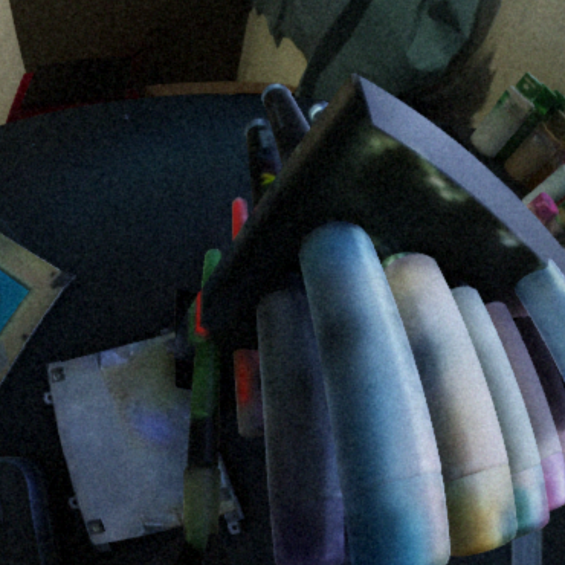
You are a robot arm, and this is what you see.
depth check: pixel (232, 281) vs the clear ruler at pixel (526, 550), which is farther
A) the clear ruler at pixel (526, 550) B) pixel (232, 281)
A
depth check: pixel (225, 446) vs the green pen at pixel (203, 524), which is farther
A) pixel (225, 446) B) the green pen at pixel (203, 524)
A
depth check: pixel (161, 57) vs pixel (200, 519), which is farther
A) pixel (161, 57) B) pixel (200, 519)
A
depth check: pixel (116, 110) vs pixel (226, 355), which is farther
A) pixel (226, 355) B) pixel (116, 110)
B
Tell me the distance from the viewpoint to pixel (264, 209).
A) 69mm B) 137mm C) 97mm
A
In three-dimensional space, how far apart are pixel (264, 209) and the green pen at pixel (203, 524)?
A) 307mm B) 83mm C) 159mm
B
